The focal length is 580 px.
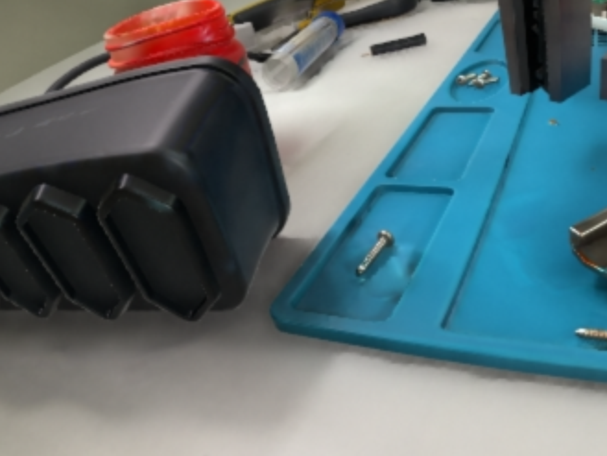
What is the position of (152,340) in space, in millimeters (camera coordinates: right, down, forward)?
(-40, 29, 147)

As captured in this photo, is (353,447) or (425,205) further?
(425,205)

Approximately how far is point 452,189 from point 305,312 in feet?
0.208

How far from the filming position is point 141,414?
124 millimetres

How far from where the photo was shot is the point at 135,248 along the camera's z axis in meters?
0.135

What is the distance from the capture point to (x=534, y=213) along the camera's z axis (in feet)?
0.495

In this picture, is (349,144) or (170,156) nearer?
(170,156)

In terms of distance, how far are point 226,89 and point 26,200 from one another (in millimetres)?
56

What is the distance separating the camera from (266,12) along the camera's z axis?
0.391 m

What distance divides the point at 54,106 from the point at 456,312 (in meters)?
0.120

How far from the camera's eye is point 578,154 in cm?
17.3

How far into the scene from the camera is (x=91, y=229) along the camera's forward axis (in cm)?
13.2

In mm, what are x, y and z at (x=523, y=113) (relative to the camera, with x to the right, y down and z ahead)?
(82, -43, 204)

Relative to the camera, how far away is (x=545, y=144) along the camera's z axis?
7.21 inches

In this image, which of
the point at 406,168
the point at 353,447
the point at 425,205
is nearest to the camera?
the point at 353,447

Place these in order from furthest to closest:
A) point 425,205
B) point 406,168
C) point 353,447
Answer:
point 406,168 → point 425,205 → point 353,447

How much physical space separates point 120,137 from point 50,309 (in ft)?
0.211

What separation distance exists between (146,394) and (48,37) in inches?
27.92

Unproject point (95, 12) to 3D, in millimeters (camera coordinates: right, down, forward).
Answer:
(-301, -309, 759)

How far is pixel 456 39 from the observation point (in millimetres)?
326

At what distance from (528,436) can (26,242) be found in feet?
0.422

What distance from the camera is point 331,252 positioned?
0.156 m
